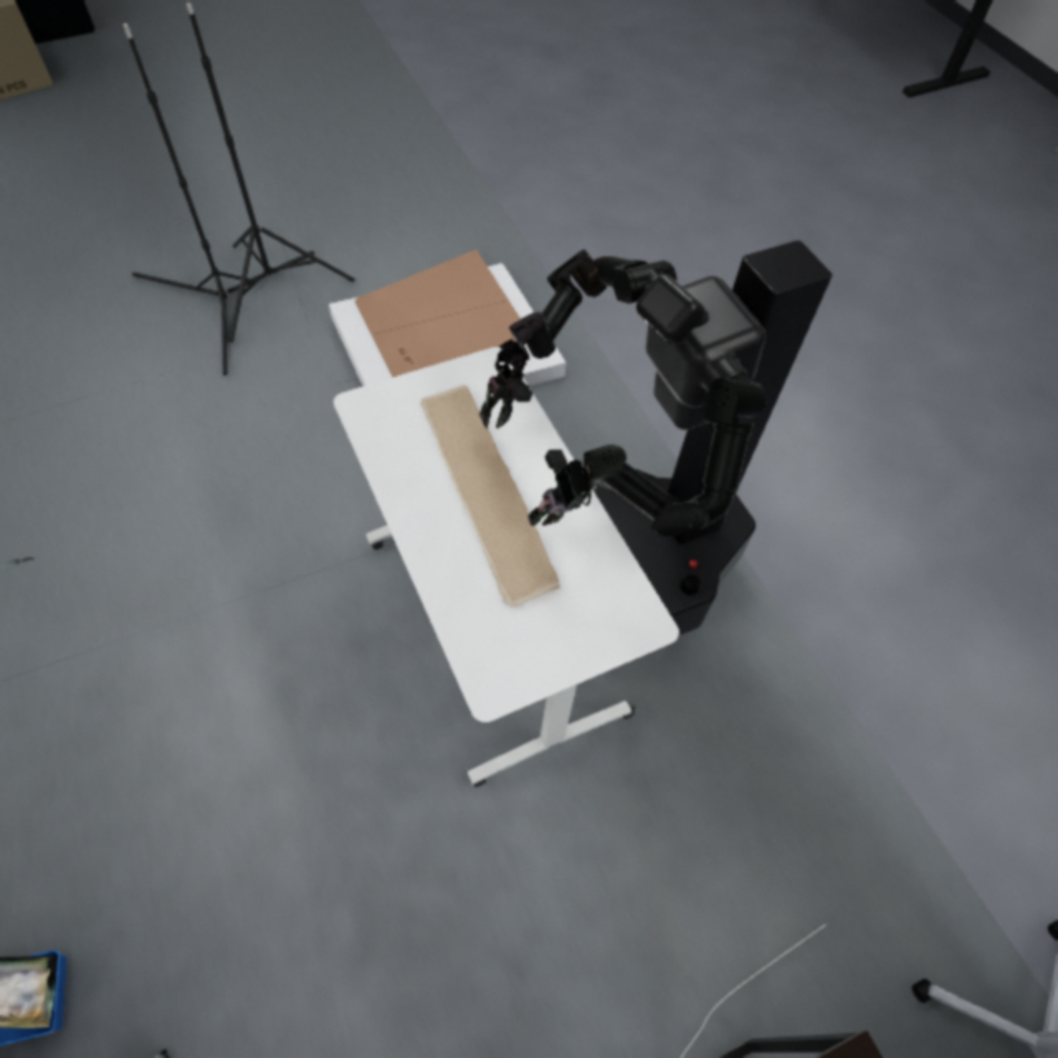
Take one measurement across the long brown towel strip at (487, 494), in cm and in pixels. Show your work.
Real span ~ 16.5 cm
Edge pixels: (464, 504), (515, 483)
Span in pixels = sqrt((515 - 464)**2 + (504 - 483)**2) = 55 px
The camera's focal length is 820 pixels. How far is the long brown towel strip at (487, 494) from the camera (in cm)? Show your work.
Depth = focal length * real span / span in pixels = 820 * 16.5 / 55 = 246.0 cm
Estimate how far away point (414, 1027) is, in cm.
238.9
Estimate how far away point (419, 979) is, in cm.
245.4
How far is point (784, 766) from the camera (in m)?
2.834
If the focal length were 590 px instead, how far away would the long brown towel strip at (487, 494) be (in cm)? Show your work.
Depth = focal length * real span / span in pixels = 590 * 16.5 / 55 = 177.0 cm
